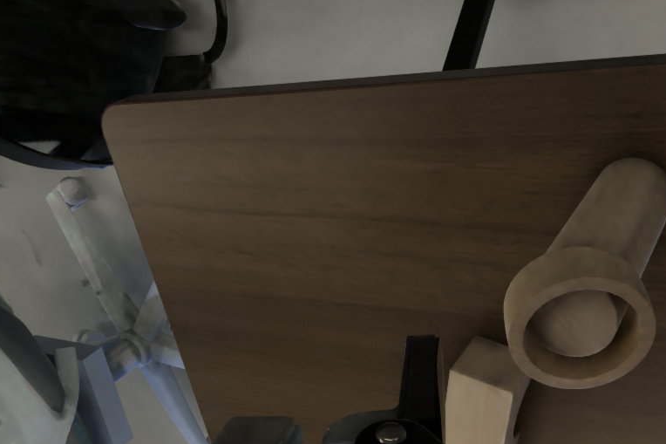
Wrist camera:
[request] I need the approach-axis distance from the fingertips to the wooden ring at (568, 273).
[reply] 4.7 cm
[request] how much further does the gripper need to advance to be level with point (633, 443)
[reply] 15.9 cm
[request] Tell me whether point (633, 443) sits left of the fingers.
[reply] no
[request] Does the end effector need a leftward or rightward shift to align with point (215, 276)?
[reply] left
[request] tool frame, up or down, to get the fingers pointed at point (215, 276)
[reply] down
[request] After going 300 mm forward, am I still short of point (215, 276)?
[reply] no
